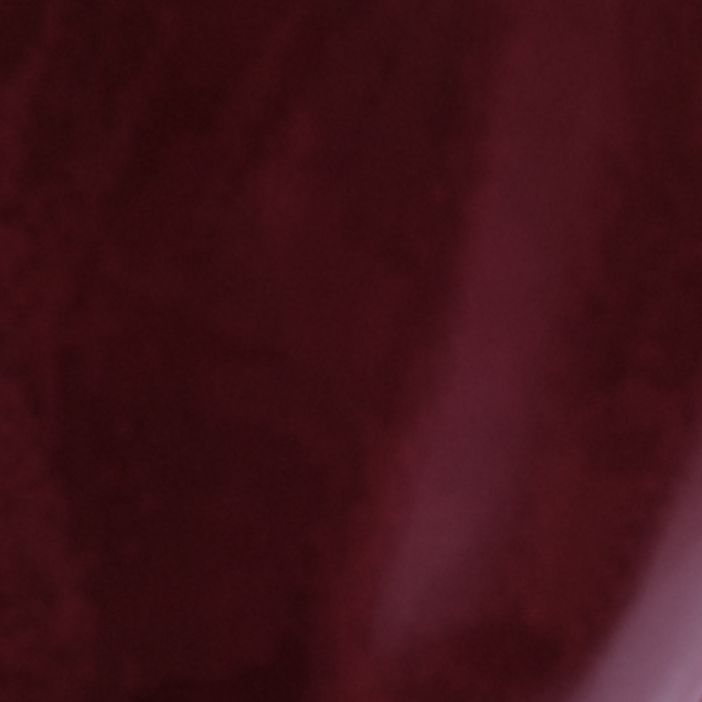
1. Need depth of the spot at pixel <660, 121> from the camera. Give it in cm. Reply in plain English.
Approximately 4.4 cm.
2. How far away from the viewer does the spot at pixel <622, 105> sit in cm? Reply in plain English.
Its depth is about 4.3 cm.
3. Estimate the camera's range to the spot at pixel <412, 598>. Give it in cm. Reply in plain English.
Somewhere near 4.8 cm.
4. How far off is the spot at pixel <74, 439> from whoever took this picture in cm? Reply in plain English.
The depth is 4.6 cm.
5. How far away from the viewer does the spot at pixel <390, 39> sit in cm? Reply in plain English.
Estimated at 4.1 cm.
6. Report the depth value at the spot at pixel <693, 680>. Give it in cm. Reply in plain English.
The depth is 5.6 cm.
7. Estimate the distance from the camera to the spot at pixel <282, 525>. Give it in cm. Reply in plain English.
About 4.6 cm from the camera.
